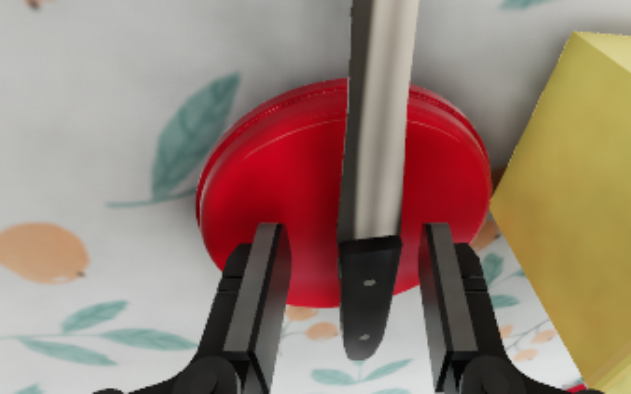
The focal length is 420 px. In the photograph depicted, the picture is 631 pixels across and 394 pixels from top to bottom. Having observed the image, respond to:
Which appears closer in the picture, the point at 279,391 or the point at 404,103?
the point at 404,103

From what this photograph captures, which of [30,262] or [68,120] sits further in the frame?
[30,262]

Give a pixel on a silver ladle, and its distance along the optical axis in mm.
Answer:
(368, 172), 95 mm

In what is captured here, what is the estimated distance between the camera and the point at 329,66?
107mm

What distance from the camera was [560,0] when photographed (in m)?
0.099

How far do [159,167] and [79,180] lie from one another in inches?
0.88

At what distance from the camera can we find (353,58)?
7.2 centimetres

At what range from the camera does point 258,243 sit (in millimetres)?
111

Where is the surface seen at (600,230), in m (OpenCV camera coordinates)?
(0.072, 0.009, 0.099)

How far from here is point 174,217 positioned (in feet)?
0.461

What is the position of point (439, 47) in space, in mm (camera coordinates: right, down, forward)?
(33, -40, 106)

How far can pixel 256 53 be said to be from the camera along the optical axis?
0.337ft

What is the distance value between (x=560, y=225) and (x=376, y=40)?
0.082 metres

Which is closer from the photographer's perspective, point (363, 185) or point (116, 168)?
point (363, 185)

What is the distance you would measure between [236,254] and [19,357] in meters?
0.132

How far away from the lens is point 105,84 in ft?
0.349

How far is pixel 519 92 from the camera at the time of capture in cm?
11.8

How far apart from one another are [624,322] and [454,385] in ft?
0.149
